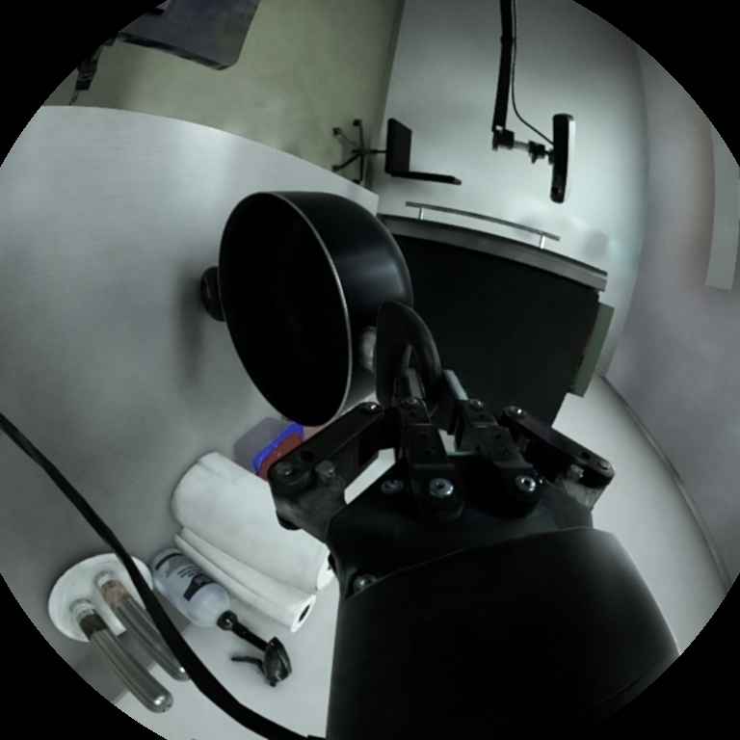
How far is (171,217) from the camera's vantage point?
0.915 feet

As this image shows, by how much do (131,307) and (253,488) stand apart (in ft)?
1.060

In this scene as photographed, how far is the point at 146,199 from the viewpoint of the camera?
23.5cm

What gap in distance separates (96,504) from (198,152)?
50.8cm

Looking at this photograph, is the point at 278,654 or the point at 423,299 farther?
the point at 423,299

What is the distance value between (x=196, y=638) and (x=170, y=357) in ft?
1.731

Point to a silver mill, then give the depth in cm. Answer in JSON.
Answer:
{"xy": [123, 589], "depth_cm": 23.7}

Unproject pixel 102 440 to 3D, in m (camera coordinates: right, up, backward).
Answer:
(-0.353, -0.093, -0.260)

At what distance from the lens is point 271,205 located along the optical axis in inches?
10.63

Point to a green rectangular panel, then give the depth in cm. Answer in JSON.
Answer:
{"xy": [595, 349], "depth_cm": 89.3}

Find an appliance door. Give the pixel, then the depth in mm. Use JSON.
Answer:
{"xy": [579, 270], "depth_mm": 712}

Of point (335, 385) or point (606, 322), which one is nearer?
point (335, 385)

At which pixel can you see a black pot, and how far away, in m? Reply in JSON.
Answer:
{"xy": [315, 268], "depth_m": 0.352}

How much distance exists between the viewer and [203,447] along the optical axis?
0.457 m

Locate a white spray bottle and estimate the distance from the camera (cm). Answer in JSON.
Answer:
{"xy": [164, 568], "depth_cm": 33.9}

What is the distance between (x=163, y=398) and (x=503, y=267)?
93.5 cm

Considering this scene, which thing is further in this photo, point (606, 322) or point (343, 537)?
point (606, 322)

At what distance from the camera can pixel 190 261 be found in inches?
13.23

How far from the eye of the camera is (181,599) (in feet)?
0.999

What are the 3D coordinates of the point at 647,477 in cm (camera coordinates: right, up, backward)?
(131.4, -51.0, -86.2)

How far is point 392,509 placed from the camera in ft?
0.241

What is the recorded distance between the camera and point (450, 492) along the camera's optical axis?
0.068 m
